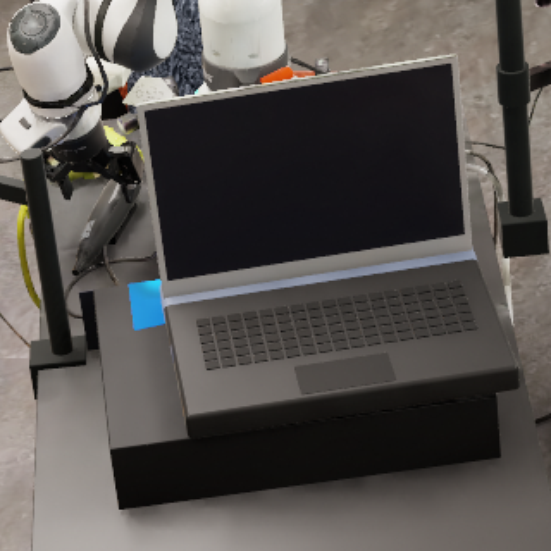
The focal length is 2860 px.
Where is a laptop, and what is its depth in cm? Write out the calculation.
Position in the image: (309, 207)
Edge pixels: (300, 77), (352, 414)
Apparent span = √((352 - 300)² + (414 - 77)²) = 341 px
Real span ≈ 40.4 cm
Distance from the camera = focal length · real span / apparent span = 2860 · 40.4 / 341 = 338.8 cm
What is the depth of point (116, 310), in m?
3.526
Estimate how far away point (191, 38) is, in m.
4.280
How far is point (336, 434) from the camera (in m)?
3.280
